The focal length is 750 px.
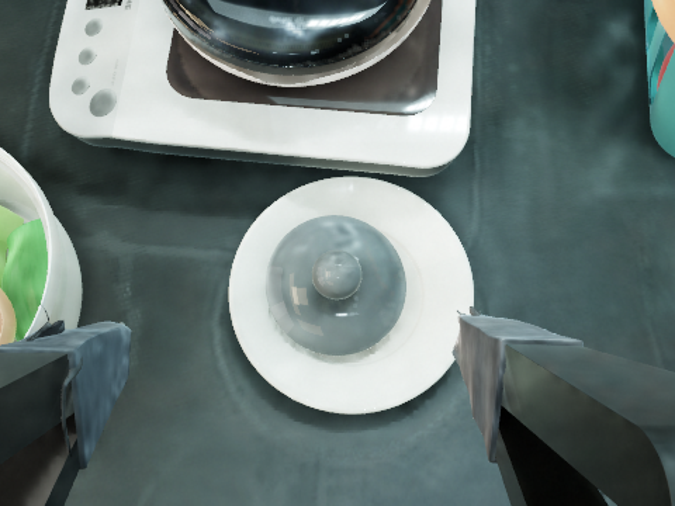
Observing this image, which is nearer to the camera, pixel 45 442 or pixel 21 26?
pixel 45 442

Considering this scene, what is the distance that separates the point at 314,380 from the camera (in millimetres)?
297

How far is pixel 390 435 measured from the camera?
29.9cm

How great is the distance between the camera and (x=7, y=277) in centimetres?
29.1

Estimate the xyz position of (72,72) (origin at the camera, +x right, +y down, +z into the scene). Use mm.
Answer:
(-114, -78, 319)

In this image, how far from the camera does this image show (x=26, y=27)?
0.355 metres

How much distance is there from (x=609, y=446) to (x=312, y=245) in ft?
0.732

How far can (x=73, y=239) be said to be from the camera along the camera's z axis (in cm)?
32.3

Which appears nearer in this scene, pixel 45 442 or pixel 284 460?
pixel 45 442

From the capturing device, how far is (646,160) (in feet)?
1.101

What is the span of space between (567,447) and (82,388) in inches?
3.09

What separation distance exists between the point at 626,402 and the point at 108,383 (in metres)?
0.092

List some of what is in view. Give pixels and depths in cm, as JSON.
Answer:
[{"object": "kettle lid", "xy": [346, 280], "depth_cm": 28.5}]

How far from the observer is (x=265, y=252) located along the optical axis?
1.028 feet

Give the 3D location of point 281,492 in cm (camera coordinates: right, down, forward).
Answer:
(-2.2, 9.4, 29.2)

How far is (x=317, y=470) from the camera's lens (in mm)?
294

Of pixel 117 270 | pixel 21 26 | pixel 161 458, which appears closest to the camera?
pixel 161 458

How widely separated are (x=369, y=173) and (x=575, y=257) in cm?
9.6
